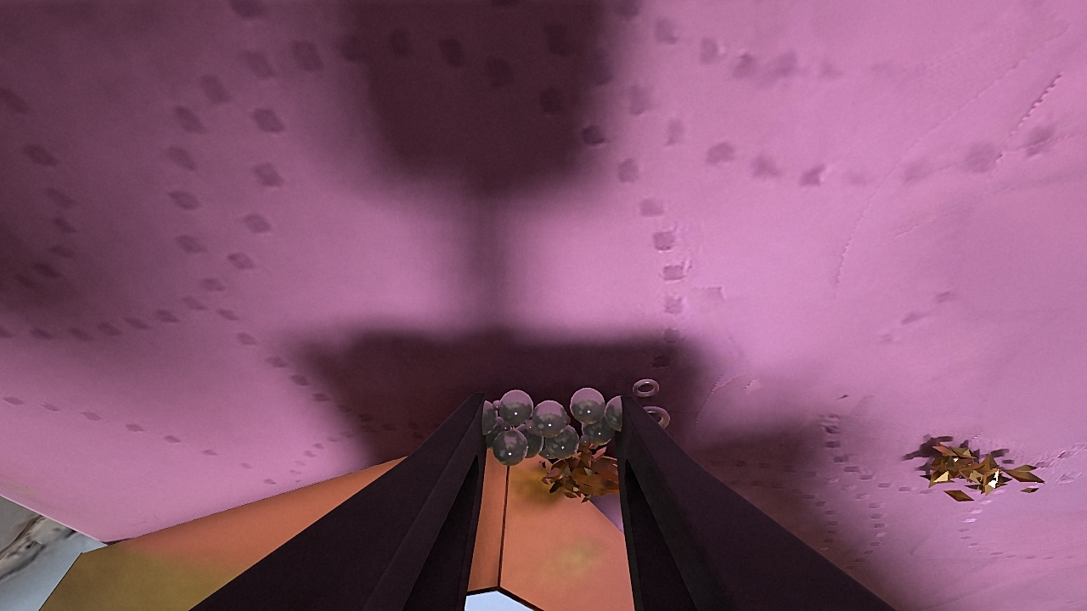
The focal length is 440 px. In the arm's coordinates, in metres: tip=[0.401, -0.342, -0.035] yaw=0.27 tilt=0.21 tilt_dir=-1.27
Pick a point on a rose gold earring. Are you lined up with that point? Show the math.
Rose gold earring: at (962, 468)
Where the gripper would land: (551, 388)
Error right in the image ≈ 0.118 m
Error up in the image ≈ -0.025 m
Image right, in the arm's axes = (cos(yaw), sin(yaw)) = (cos(0.27), sin(0.27)) = (0.964, 0.267)
Image up, in the arm's axes = (-sin(yaw), cos(yaw)) = (-0.267, 0.964)
Move = error right × image right + error up × image up = 0.118 × (0.964, 0.267) + (-0.025) × (-0.267, 0.964) = (0.120, 0.007) m
Target = tip + move = (0.401, -0.342) + (0.120, 0.007) = (0.521, -0.335) m
Distance to move = √(0.120² + 0.007²) = 0.120 m
Lined up (within 0.02 m)? 0.120 ≥ 0.02, so no
